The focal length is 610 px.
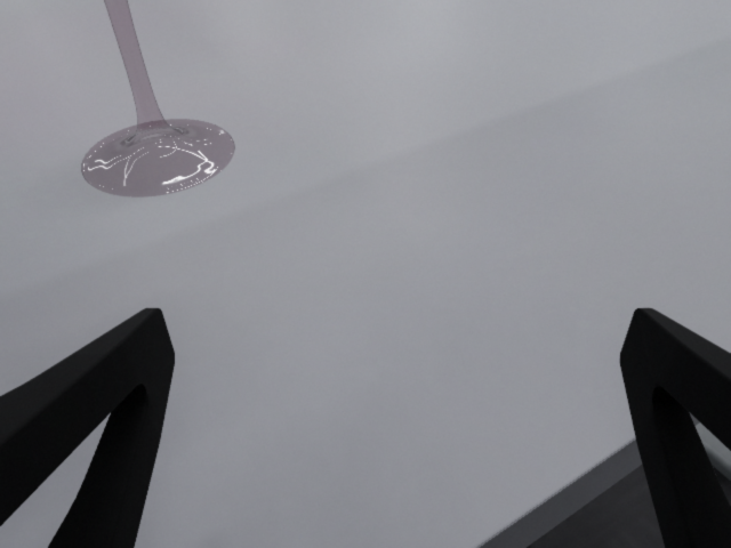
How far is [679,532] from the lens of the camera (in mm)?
98

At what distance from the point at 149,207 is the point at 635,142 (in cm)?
23.7

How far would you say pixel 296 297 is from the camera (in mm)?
222

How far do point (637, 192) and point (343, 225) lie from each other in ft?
0.435

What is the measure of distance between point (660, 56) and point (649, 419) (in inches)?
13.95

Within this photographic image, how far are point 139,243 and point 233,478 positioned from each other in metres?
0.120

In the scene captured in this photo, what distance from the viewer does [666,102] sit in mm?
338

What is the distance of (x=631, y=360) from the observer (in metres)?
0.115

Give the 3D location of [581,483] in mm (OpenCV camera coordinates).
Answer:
(60, 58, 169)

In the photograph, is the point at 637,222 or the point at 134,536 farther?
the point at 637,222

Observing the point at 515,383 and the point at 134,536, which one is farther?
the point at 515,383

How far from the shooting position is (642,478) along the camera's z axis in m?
1.013

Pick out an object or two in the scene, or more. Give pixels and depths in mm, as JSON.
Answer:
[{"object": "wine glass", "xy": [171, 147], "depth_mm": 289}]

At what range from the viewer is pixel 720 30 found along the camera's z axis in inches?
16.62

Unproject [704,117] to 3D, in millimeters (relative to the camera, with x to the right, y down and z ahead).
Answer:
(181, -84, 324)

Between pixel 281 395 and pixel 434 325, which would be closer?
pixel 281 395

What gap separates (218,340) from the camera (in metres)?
0.206

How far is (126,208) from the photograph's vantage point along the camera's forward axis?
26.8 cm
